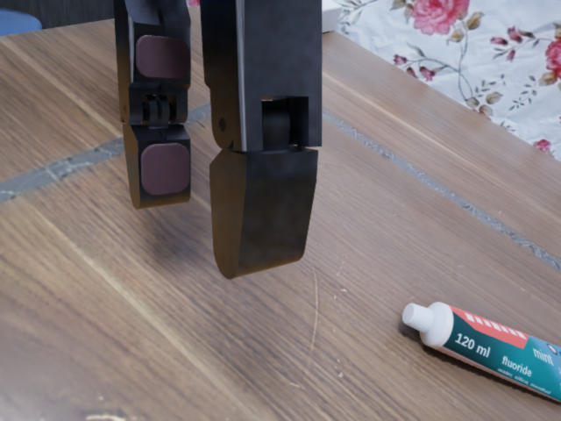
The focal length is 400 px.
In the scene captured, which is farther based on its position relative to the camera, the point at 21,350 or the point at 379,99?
the point at 379,99

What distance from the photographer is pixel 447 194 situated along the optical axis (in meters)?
0.490

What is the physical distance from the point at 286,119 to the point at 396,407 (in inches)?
9.23

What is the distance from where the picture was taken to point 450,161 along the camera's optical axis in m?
0.545

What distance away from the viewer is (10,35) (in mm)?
459

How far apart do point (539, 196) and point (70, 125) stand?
58.2 cm

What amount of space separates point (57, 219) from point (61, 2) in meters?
1.826

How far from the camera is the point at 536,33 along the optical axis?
0.602 meters

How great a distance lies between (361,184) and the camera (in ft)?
1.490

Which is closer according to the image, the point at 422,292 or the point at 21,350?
the point at 21,350

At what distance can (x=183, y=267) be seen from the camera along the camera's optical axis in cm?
31.5

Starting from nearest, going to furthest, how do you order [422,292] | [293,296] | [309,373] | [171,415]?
1. [171,415]
2. [309,373]
3. [293,296]
4. [422,292]

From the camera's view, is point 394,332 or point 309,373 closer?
point 309,373

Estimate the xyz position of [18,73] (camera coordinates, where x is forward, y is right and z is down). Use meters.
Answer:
(0.418, -0.271, -0.142)

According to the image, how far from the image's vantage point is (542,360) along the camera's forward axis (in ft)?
1.069

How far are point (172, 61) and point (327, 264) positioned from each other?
212 mm

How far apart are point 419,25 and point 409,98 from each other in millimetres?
136

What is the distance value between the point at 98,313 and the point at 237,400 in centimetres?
10.9

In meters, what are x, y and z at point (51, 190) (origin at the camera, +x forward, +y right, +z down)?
(0.329, -0.187, -0.016)

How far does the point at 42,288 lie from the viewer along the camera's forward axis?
0.895ft

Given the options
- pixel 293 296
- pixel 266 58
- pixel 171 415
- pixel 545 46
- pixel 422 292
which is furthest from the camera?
pixel 545 46

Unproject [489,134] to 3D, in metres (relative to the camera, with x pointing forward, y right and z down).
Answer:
(0.639, 0.331, -0.120)

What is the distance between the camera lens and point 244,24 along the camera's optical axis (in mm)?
128
